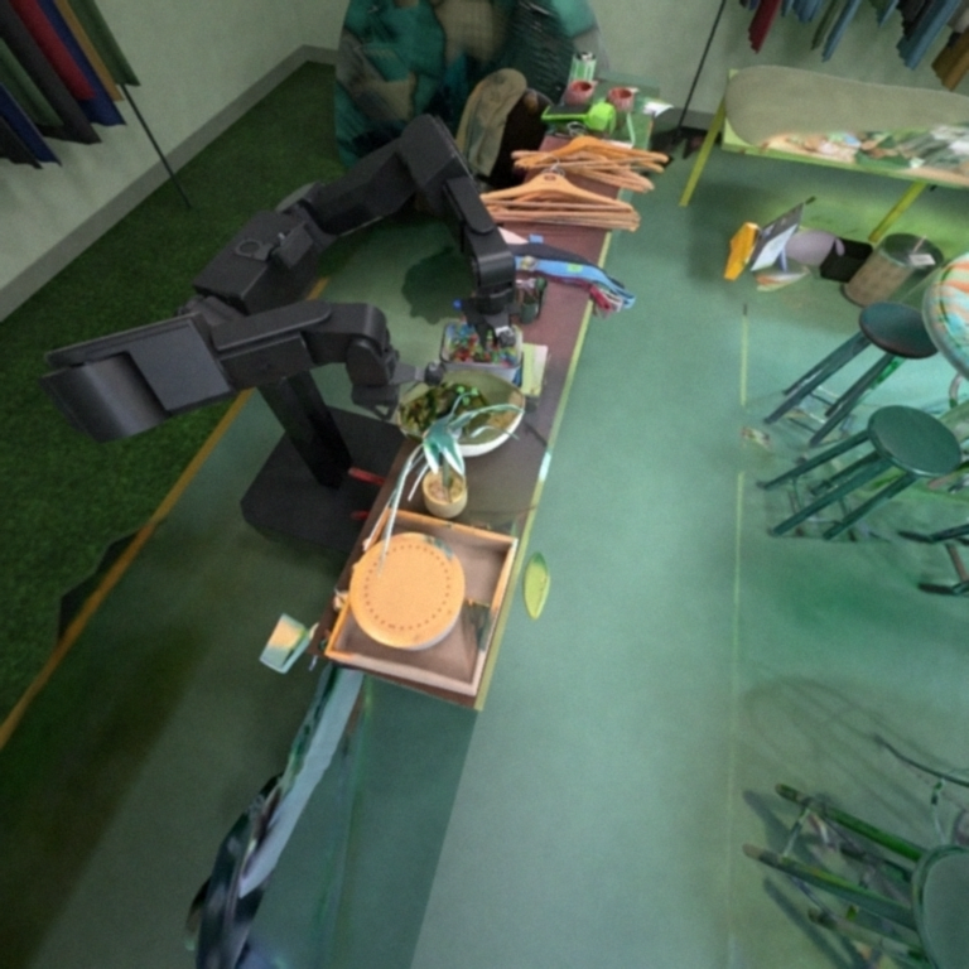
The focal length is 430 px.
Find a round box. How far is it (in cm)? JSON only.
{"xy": [418, 564], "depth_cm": 62.6}
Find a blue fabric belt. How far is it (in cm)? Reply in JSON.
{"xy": [626, 303], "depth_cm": 110.2}
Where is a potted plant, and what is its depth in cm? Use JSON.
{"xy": [442, 501], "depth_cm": 74.3}
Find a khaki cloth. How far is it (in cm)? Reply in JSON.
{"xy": [506, 88], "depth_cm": 182.2}
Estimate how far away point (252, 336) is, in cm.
53.7
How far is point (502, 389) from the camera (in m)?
0.883
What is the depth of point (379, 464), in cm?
180.1
